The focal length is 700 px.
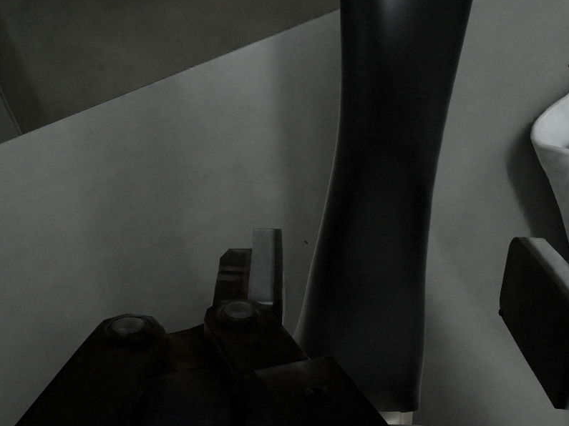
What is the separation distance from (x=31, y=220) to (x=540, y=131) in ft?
0.548

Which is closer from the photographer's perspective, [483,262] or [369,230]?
[369,230]

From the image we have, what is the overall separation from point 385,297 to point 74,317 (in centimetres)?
11.4

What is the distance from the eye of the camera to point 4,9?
3.502ft

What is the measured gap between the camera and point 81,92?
110.5 cm

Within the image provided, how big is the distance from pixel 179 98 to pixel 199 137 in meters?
0.014

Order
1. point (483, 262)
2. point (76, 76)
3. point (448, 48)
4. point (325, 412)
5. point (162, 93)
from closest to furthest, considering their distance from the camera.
point (325, 412), point (448, 48), point (162, 93), point (483, 262), point (76, 76)

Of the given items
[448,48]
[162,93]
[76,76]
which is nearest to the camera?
[448,48]

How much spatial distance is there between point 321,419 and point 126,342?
37 millimetres

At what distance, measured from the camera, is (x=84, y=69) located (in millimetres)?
1099

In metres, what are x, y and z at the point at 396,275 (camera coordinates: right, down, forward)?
(0.027, 0.015, 0.169)

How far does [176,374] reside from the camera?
0.114 meters

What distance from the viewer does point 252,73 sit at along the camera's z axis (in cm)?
22.6

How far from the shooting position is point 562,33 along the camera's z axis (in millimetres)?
238

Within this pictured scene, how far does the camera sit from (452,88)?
6.02 inches

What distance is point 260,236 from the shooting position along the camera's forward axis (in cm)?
15.6

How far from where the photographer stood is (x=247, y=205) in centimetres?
23.4

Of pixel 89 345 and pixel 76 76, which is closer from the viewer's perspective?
pixel 89 345

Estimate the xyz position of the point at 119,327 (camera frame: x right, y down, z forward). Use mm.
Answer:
(-27, 19, 113)

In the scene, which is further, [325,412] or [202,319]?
[202,319]

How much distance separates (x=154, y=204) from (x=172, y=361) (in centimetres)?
11.9

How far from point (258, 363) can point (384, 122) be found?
65 millimetres

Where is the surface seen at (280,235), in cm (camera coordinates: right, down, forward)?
(-0.1, 0.5, 15.7)
